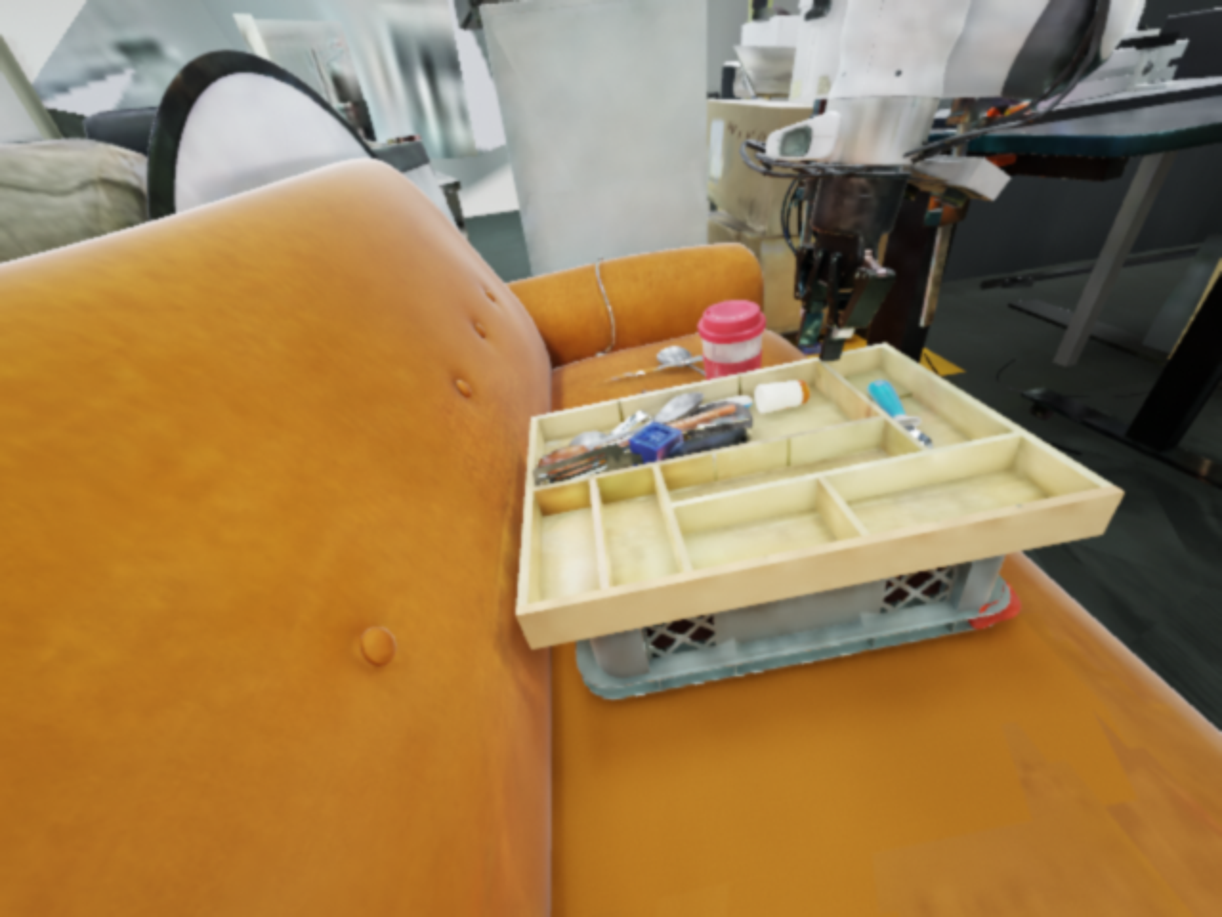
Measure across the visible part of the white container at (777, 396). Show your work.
Real size ≈ 6.0 cm
Opposite edges: (756, 399), (809, 392)
Size in pixels = sqrt((809 - 756)^2 + (399 - 392)^2) = 53 px
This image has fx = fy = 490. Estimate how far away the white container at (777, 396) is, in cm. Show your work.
Distance from the camera = focal length * real size / size in pixels = 490 * 6.0 / 53 = 55.5 cm
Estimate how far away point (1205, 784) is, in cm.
34.4
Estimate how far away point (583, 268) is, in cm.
114.0
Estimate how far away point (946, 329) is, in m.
1.993
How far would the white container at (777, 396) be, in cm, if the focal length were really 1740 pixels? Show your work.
Distance from the camera = focal length * real size / size in pixels = 1740 * 6.0 / 53 = 197.0 cm
